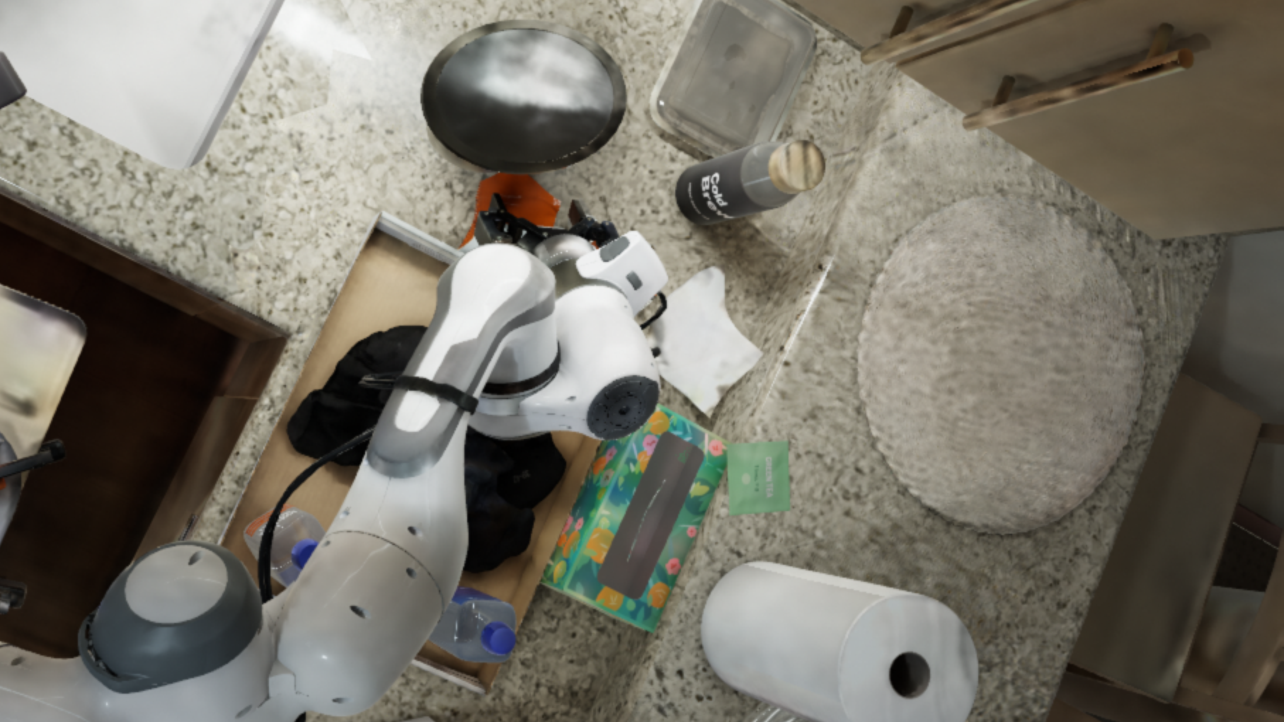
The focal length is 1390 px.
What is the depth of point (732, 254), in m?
1.618
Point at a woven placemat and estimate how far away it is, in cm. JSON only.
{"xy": [959, 303], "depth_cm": 158.0}
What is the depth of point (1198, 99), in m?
0.877
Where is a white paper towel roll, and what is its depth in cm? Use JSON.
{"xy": [908, 695], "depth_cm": 124.3}
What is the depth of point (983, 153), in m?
1.597
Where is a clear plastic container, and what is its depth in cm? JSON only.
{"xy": [738, 34], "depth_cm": 155.9}
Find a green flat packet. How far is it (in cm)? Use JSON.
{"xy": [762, 466], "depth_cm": 149.7}
